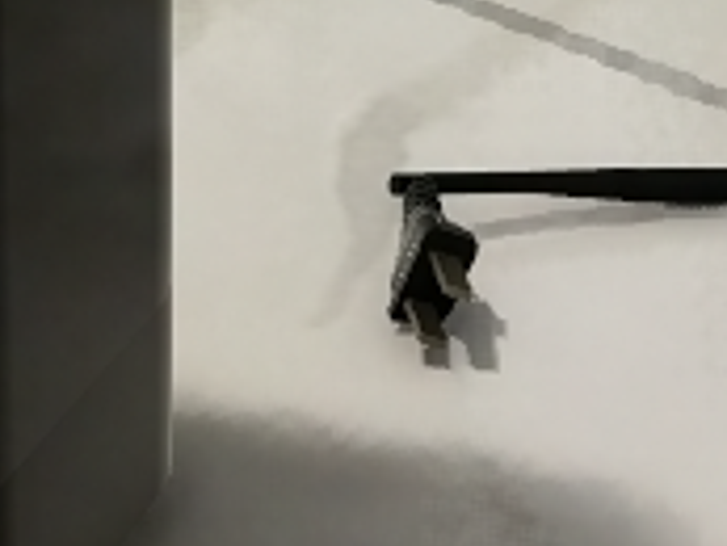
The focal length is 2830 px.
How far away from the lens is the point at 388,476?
0.576 m

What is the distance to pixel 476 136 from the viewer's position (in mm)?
731

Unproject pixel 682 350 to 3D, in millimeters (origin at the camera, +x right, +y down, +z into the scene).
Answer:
(71, 17, 629)

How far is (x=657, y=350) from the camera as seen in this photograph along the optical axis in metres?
0.629

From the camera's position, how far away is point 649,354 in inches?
24.69

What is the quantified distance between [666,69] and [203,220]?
161 mm

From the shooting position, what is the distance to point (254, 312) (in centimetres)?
63.8

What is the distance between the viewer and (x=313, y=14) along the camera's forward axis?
2.633 feet

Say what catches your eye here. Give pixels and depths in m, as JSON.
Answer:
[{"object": "black power cord", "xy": [422, 300], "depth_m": 0.630}]

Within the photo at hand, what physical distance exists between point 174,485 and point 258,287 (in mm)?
89

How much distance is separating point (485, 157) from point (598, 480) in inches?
6.28

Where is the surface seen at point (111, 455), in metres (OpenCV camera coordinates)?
(-0.046, 0.034, 0.531)

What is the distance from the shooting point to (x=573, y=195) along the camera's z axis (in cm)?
68.6

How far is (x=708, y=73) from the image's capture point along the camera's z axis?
2.545ft
